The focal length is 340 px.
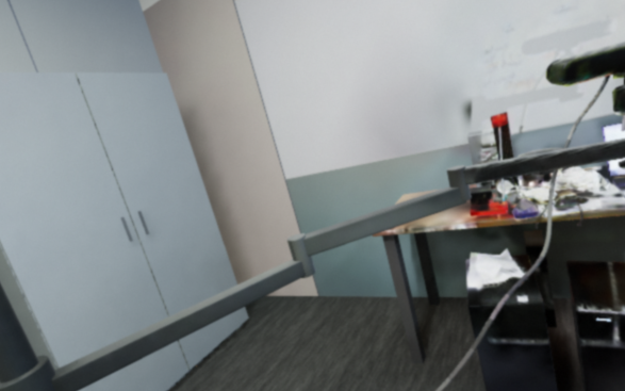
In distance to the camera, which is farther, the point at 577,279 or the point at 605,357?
the point at 577,279

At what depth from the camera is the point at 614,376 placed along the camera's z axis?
1.094 metres

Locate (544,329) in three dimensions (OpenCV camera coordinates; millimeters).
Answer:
(797, 453, 1133)

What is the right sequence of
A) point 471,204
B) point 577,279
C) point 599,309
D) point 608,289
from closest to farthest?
point 599,309 → point 608,289 → point 577,279 → point 471,204

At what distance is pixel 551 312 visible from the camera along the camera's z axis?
1.649 metres

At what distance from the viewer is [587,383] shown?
45.09 inches

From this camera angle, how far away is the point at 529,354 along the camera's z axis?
1.171 meters

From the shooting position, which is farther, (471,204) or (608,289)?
(471,204)

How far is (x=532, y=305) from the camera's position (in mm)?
1126

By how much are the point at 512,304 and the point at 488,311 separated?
0.083 m

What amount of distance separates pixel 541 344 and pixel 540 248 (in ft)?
1.953

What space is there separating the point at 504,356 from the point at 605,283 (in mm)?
437

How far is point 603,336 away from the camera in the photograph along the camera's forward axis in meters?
1.078

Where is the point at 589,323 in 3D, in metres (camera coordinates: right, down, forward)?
(0.915, 0.417, 1.089)

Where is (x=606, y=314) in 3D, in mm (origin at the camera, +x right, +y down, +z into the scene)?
(944, 378, 1057)

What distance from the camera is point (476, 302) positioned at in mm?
1216

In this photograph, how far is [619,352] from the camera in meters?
1.067

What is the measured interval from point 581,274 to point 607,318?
0.246m

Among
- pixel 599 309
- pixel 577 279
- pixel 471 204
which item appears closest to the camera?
pixel 599 309

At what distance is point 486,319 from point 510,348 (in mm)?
137

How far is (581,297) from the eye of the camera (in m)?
1.146

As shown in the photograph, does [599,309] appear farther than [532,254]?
No

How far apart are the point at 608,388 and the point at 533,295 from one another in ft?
1.245
